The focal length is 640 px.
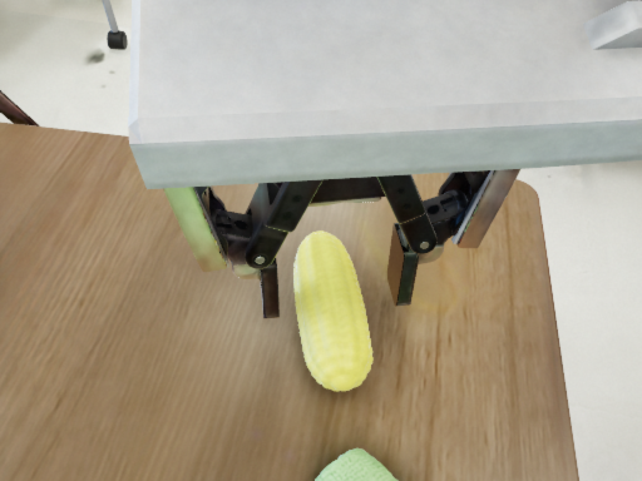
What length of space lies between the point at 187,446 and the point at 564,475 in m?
0.16

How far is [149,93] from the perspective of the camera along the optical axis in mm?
116

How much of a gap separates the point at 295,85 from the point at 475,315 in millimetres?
239

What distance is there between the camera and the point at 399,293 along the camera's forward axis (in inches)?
11.79

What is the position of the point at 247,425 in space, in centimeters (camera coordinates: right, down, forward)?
(-3.3, 8.2, 28.4)

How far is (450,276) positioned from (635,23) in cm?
23.5

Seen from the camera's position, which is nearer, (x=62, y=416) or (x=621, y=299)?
(x=62, y=416)

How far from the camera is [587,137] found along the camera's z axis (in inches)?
5.14

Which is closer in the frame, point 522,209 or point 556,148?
point 556,148

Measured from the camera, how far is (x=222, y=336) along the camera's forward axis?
1.044 feet

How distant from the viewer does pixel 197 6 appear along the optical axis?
0.414ft

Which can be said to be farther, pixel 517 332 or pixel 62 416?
pixel 517 332

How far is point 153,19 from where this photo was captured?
12.4cm

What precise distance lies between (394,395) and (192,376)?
0.312 ft

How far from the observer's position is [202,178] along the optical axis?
129mm

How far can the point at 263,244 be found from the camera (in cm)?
26.1

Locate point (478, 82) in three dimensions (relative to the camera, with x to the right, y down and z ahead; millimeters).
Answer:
(30, -31, 123)

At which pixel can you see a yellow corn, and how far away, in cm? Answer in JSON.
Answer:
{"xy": [342, 315], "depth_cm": 28.8}
